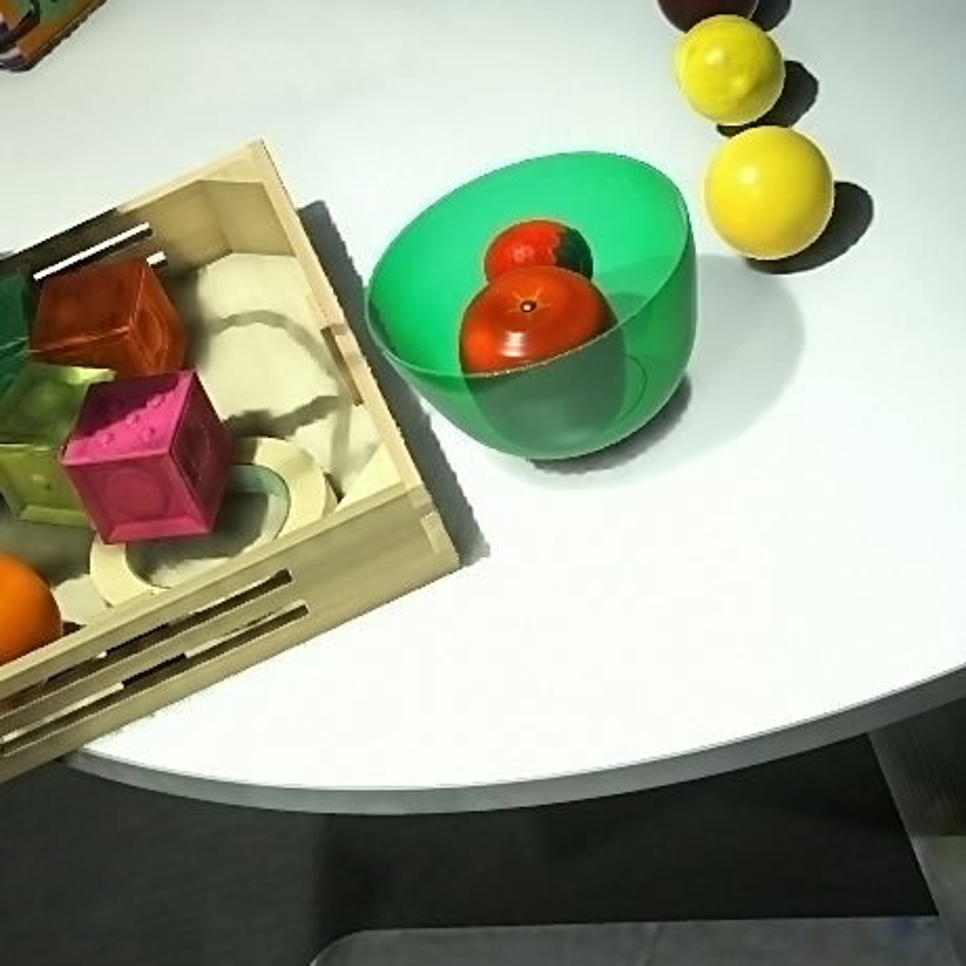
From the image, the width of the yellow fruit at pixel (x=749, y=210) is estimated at 0.2 ft.
